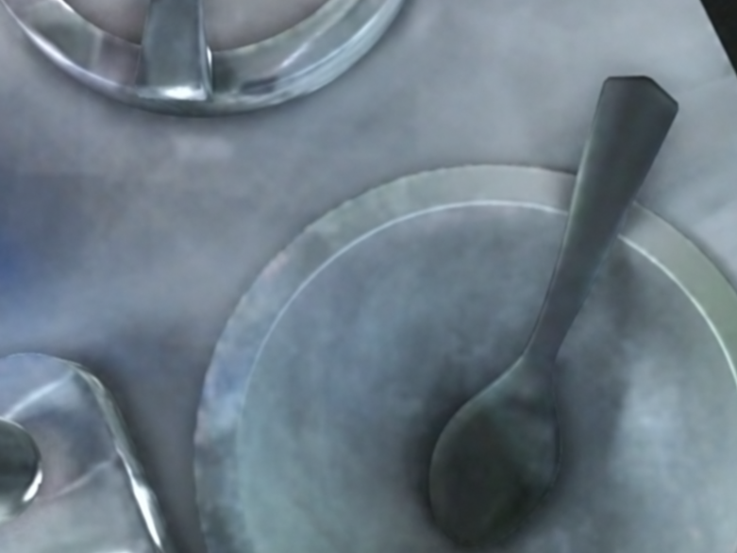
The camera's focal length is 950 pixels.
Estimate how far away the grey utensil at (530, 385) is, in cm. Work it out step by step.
Physical size ~ 15.5 cm
Endpoints: (457, 544), (666, 92)
Size in the image = sqrt((666 - 457)**2 + (544 - 92)**2) = 498 px
Depth = focal length * physical size / size in the image = 950 * 15.5 / 498 = 29.6 cm
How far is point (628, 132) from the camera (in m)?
0.257
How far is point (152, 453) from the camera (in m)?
0.264
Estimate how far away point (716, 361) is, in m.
0.276
